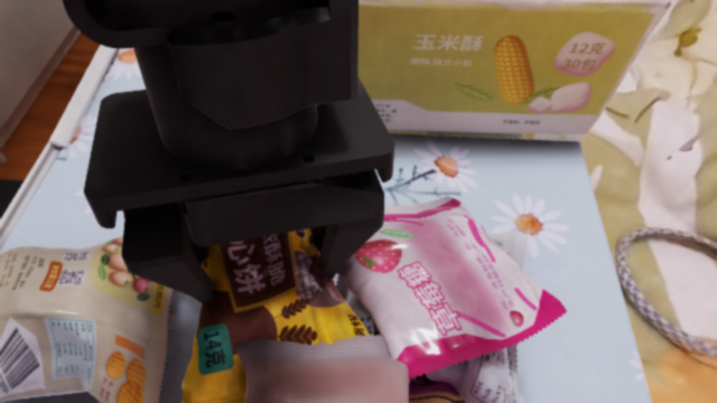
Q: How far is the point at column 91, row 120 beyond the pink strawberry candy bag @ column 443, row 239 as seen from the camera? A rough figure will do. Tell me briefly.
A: 0.16 meters, approximately.
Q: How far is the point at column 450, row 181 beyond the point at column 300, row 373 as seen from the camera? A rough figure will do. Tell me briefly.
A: 0.17 meters, approximately.
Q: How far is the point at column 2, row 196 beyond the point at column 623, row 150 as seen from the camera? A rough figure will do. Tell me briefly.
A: 0.33 meters, approximately.
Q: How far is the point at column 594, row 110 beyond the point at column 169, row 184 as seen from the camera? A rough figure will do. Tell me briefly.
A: 0.22 meters, approximately.
